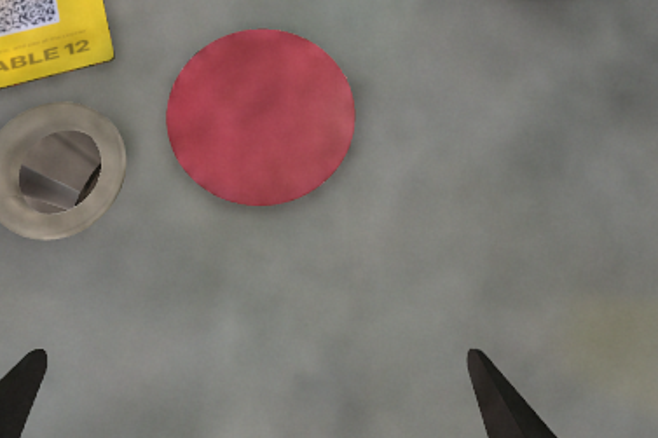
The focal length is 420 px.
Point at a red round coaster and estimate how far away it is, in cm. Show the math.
Location: (297, 105)
Edges: (195, 182), (325, 52)
Size in pixels = √((325 − 195)² + (182 − 52)²) = 184 px
Actual size ≈ 9.2 cm
Depth = focal length × actual size / size in pixels = 420 × 9.2 / 184 = 21.0 cm
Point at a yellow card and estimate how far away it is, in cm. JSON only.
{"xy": [49, 4], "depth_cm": 22.1}
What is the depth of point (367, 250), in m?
0.191
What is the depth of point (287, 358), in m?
0.181
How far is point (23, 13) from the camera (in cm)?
22.0
